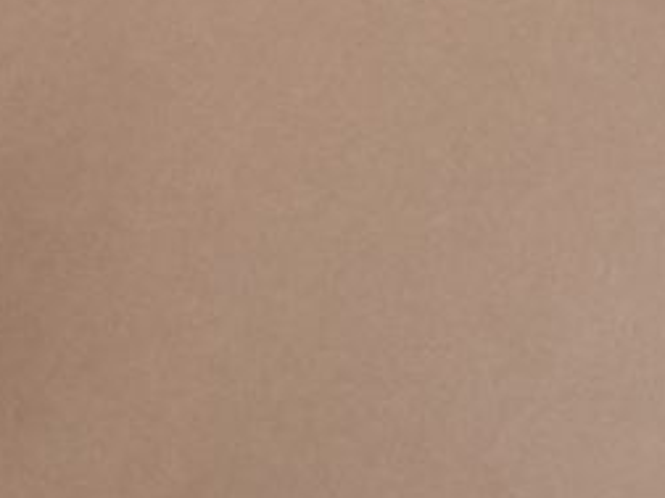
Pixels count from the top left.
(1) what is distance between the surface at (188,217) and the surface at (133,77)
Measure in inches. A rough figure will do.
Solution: approx. 1 in
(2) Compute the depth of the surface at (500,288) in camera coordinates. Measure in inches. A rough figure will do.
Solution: approx. 15 in
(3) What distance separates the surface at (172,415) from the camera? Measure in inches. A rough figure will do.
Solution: approx. 14 in
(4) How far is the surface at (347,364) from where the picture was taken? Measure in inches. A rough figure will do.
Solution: approx. 14 in
